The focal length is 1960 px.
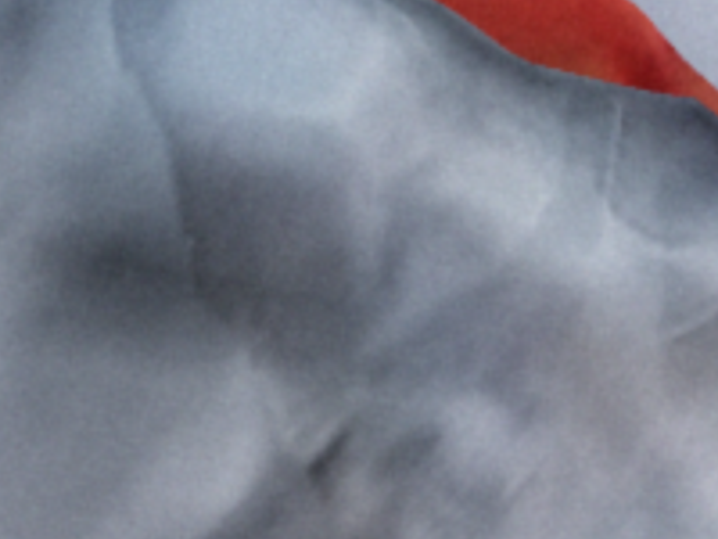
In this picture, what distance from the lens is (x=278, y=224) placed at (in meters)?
0.18

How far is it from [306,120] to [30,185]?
0.03 meters

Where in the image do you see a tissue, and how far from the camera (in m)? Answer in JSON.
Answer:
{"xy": [285, 228], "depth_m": 0.184}

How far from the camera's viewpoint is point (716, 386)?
0.736 ft

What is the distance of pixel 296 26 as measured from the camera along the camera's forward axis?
0.603 ft

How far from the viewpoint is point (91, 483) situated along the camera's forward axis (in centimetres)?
17.7

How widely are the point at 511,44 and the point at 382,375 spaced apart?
2.43 inches

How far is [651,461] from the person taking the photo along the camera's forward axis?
0.723 ft

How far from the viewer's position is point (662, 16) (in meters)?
0.29

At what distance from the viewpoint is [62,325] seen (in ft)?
0.58

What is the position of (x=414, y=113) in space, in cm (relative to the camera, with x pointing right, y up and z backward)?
(0.6, 1.5, -19.4)

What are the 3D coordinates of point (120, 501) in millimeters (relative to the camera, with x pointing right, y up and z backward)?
(-21, -21, -179)

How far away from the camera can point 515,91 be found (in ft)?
0.69
